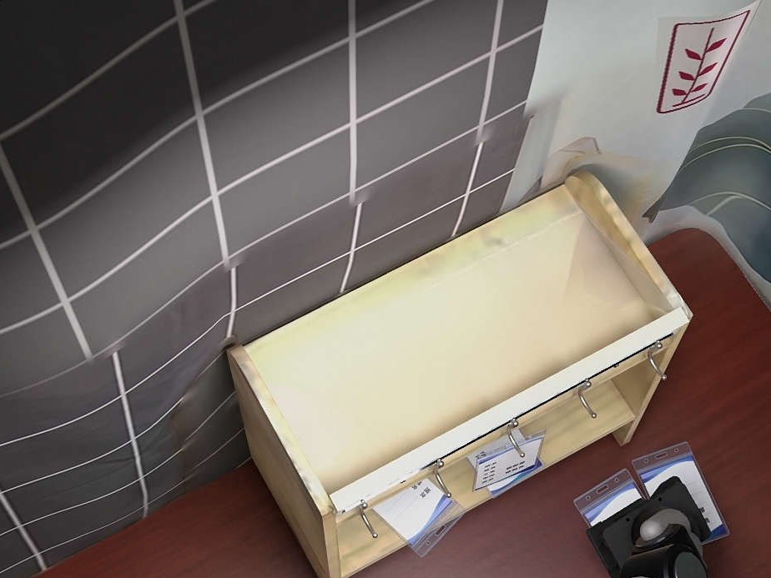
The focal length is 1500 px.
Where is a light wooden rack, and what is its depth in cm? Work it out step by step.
Position in the image: (546, 339)
Opposite edges: (267, 484), (660, 267)
Apparent span = sqrt((660 - 267)^2 + (484 - 267)^2) = 449 px
Physical span: about 45.5 cm
Distance = focal length * physical span / apparent span = 1500 * 45.5 / 449 = 152.0 cm
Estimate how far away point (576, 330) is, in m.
1.447
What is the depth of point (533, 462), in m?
1.487
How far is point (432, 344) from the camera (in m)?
1.438
